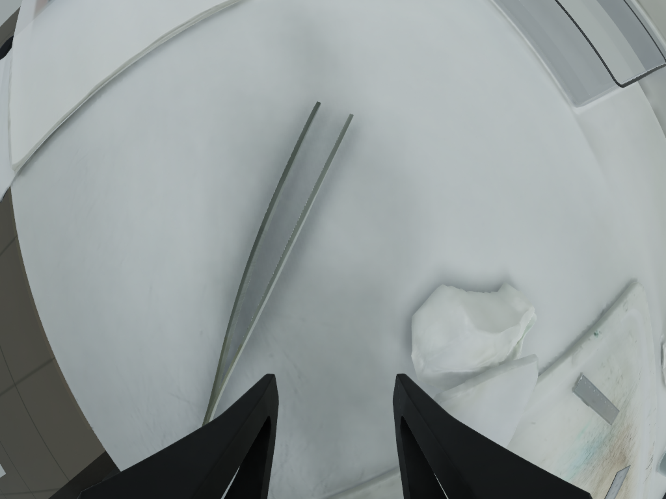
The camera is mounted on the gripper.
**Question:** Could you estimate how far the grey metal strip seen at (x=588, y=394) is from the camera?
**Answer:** 0.150 meters.

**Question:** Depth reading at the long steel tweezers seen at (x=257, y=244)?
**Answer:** 0.145 meters.

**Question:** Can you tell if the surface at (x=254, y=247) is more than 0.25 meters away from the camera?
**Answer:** No.

